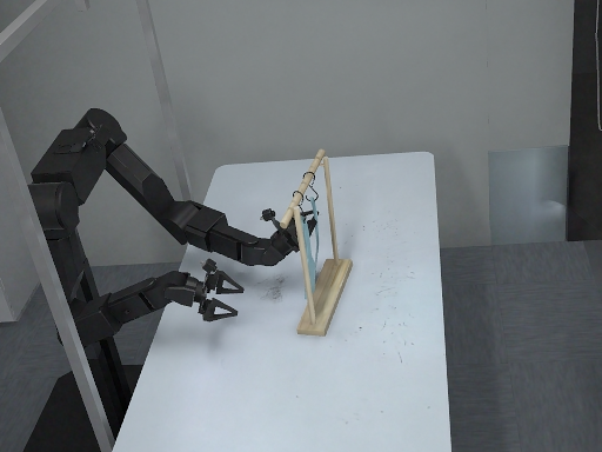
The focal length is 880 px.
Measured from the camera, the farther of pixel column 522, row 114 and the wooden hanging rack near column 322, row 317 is pixel column 522, row 114.
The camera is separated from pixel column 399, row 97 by 361 centimeters.
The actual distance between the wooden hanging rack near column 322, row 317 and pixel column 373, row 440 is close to 46 centimeters.
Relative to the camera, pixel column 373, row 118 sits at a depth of 368 centimeters.
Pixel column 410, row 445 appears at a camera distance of 199 centimeters.
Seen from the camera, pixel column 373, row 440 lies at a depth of 201 centimeters.
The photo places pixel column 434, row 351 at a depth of 224 centimeters.
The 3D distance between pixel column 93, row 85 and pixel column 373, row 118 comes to 119 centimeters.
